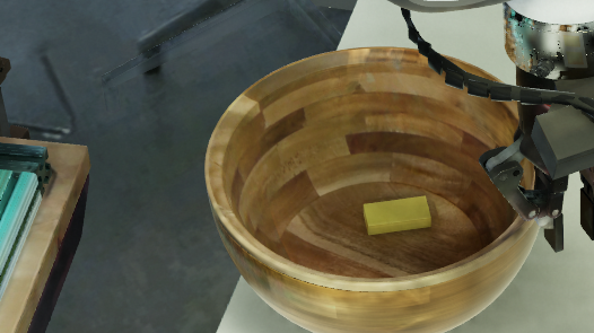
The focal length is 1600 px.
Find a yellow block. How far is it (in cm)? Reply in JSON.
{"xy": [416, 207], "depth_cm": 151.2}
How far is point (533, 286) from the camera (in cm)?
148.3
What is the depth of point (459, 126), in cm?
151.1
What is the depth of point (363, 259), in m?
1.48
